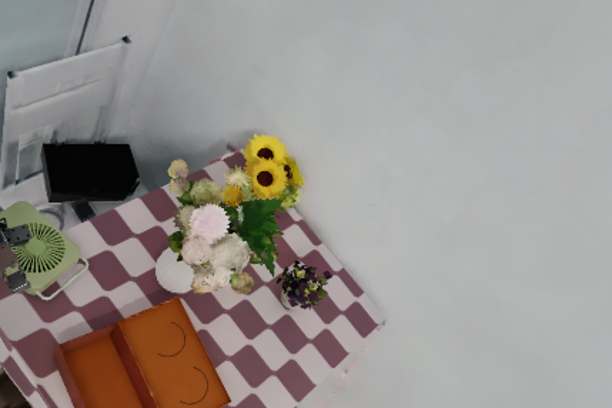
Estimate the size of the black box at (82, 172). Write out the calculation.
True size: about 26.3 cm
Endpoints: (43, 172), (138, 172)
Size in pixels = 138 - 43 = 95 px
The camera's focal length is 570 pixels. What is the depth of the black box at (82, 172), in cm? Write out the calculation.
Depth = focal length * true size / size in pixels = 570 * 26.3 / 95 = 157.8 cm
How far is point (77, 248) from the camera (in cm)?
120.6
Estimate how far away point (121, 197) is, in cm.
173.0
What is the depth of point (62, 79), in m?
1.42
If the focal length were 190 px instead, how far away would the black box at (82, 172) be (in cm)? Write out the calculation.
Depth = focal length * true size / size in pixels = 190 * 26.3 / 95 = 52.6 cm
